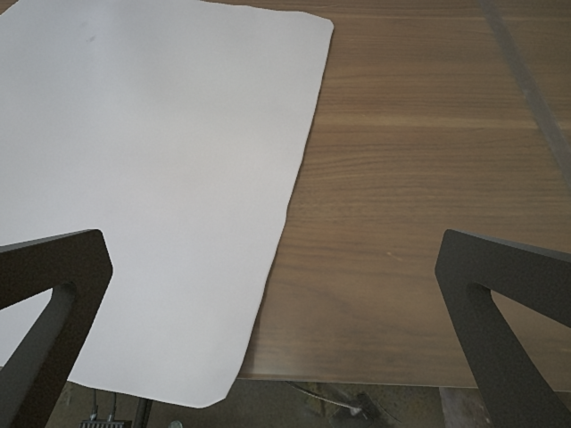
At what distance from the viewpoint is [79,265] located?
0.243 feet

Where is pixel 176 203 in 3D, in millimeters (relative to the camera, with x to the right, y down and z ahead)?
(-87, -8, 254)

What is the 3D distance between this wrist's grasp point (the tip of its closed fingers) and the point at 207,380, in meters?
0.141

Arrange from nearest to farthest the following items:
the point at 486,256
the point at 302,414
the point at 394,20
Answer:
1. the point at 486,256
2. the point at 394,20
3. the point at 302,414

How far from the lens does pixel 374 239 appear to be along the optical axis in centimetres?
24.2

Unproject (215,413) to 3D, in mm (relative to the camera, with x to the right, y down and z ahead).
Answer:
(-204, 580, 927)

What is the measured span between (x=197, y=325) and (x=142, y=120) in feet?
0.644

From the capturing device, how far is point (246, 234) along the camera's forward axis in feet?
0.796

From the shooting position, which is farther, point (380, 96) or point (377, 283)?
point (380, 96)

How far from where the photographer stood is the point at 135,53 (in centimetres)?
34.1

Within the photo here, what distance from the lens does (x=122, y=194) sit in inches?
10.14

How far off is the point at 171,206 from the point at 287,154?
106mm

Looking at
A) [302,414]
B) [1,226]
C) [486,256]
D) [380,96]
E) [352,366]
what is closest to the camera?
[486,256]

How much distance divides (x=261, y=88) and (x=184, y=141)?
98 mm

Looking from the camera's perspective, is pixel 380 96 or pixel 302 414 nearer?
pixel 380 96

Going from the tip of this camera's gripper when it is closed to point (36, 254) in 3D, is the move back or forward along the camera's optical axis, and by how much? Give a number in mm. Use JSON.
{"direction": "back", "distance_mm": 25}

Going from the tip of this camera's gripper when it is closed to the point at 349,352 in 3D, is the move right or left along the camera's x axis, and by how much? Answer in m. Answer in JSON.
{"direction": "right", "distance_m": 0.044}

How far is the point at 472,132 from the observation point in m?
0.294

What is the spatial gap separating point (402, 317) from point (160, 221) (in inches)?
7.50

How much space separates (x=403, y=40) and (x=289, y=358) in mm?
354

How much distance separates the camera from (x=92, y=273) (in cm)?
7.9

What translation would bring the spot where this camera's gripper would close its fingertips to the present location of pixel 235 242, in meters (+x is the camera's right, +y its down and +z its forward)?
(-0.035, 0.012, 0.152)

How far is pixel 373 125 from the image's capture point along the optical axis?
0.980 feet

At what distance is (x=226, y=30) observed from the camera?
365mm

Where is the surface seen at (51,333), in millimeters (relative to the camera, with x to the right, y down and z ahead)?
(-50, 25, 68)

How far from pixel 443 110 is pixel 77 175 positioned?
33.8 centimetres

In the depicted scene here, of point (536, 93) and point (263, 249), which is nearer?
point (263, 249)
